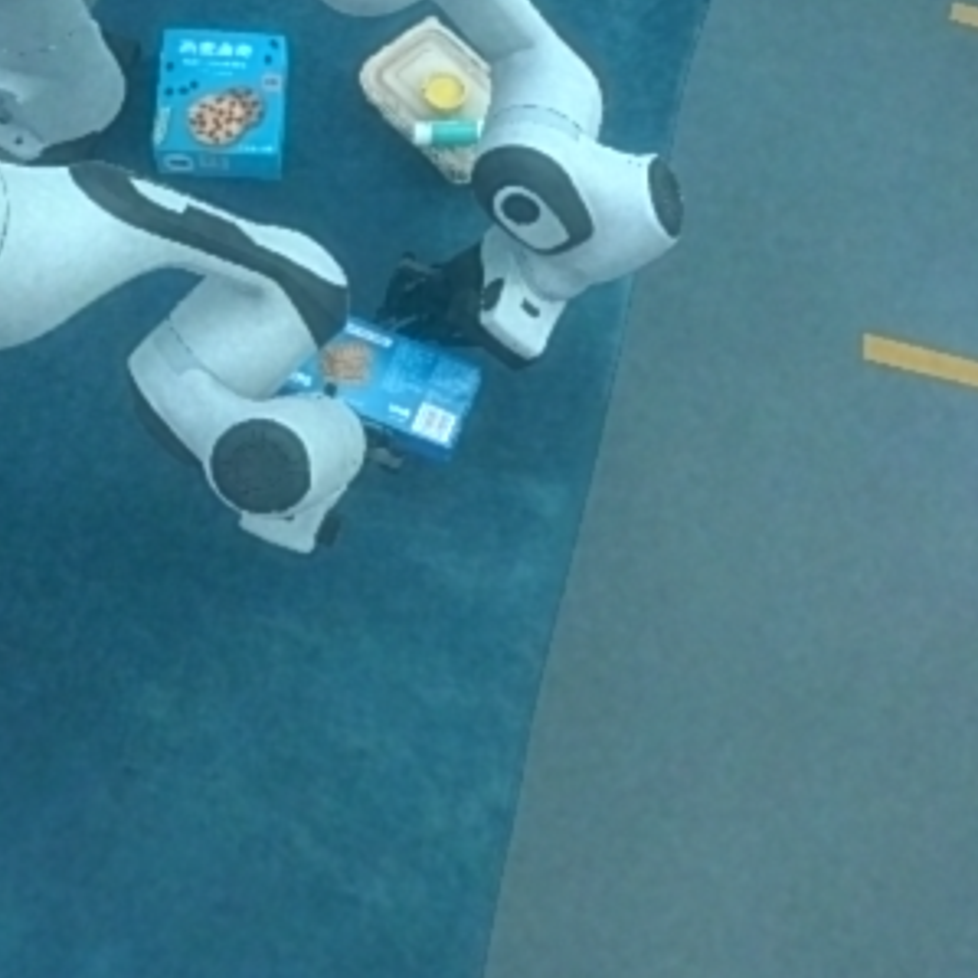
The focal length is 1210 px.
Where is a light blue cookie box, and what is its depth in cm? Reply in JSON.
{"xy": [207, 116], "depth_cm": 132.7}
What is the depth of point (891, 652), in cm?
201.3
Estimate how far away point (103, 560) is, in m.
1.210
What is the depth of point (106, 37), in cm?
137.7
